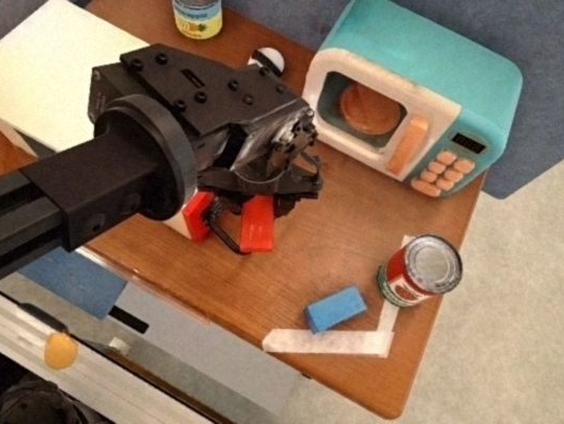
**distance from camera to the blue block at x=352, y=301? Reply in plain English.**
It's roughly 42 cm from the lens.

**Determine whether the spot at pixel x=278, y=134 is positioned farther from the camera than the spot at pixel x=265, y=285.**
No.

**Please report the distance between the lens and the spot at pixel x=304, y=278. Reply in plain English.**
About 45 cm.

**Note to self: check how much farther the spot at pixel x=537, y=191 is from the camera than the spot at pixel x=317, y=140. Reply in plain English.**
80 cm.

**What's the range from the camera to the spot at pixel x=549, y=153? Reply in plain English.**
The depth is 53 cm.

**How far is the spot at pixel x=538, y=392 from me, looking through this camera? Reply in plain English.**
That's 107 cm.

